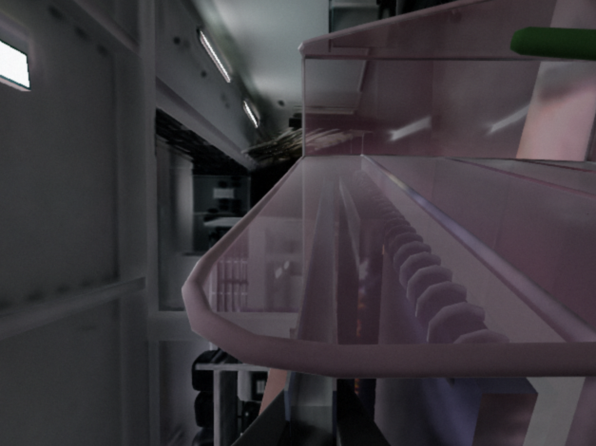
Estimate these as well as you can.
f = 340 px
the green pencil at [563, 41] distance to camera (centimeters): 12.5
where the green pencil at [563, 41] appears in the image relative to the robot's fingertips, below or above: above
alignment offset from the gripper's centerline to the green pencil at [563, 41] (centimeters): right by 8.9 / up by 9.9
